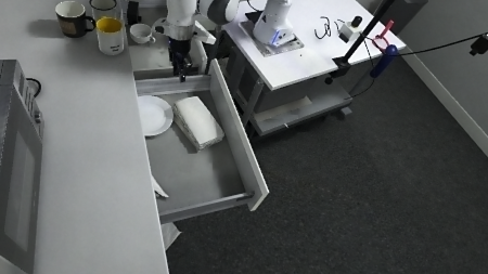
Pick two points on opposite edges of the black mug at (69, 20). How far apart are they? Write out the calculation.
Actual size ≈ 10.3 cm
Edges: (59, 26), (85, 11)
Size in the image = √((85 − 59)² + (26 − 11)²) = 30 px
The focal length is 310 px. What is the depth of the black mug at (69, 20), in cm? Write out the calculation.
Distance = focal length × actual size / size in the image = 310 × 10.3 / 30 = 106.4 cm
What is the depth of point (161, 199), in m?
1.001
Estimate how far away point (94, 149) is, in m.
0.847
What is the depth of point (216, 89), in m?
1.250
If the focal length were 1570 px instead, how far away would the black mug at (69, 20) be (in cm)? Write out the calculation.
Distance = focal length × actual size / size in the image = 1570 × 10.3 / 30 = 539.0 cm
